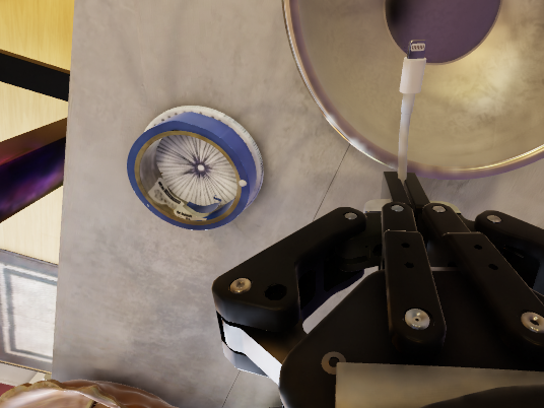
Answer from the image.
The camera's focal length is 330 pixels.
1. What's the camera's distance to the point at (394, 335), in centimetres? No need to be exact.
7 cm
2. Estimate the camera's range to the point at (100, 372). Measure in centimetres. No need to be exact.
49 cm
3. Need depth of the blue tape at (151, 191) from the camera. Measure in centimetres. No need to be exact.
29 cm
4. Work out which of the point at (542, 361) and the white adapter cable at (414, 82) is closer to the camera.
the point at (542, 361)
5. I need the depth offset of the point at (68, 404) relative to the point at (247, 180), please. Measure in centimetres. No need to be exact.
25 cm
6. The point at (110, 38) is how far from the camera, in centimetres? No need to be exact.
26 cm
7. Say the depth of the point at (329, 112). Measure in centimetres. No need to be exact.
18 cm
